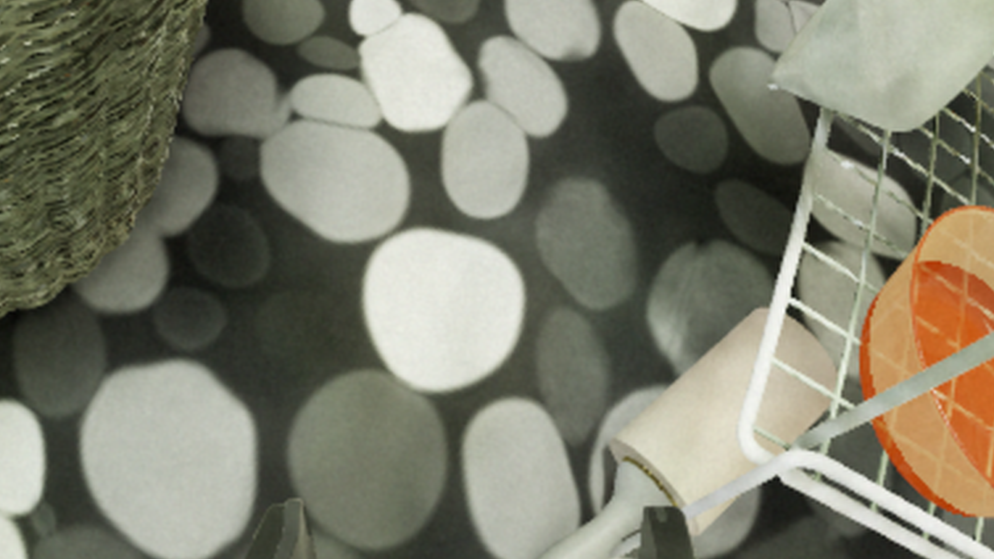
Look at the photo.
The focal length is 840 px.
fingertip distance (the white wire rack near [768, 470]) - 146 mm.
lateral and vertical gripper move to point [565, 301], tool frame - 28 mm to the right, then 62 mm down.
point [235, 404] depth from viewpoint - 356 mm.
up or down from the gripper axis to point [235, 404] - Down.
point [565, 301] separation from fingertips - 282 mm.
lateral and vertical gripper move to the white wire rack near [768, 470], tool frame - 87 mm to the right, then 54 mm down.
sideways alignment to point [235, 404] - 119 mm to the left.
